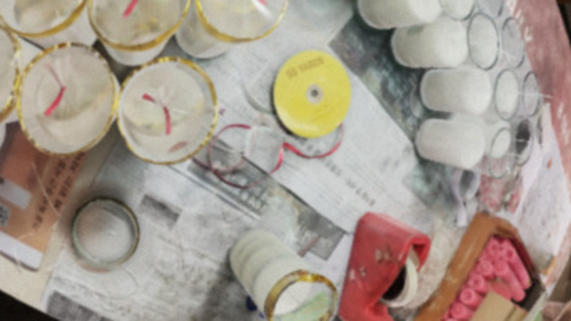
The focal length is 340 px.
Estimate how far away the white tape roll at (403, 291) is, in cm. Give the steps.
True size ≈ 7.3 cm
Opposite edges: (390, 307), (416, 268)
Size in the image = sqrt((416 - 390)^2 + (307 - 268)^2) = 47 px
Distance = focal length * true size / size in the image = 340 * 7.3 / 47 = 52.8 cm
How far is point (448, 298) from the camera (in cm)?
68.9
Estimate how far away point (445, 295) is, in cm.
69.7
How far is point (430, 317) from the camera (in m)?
0.693
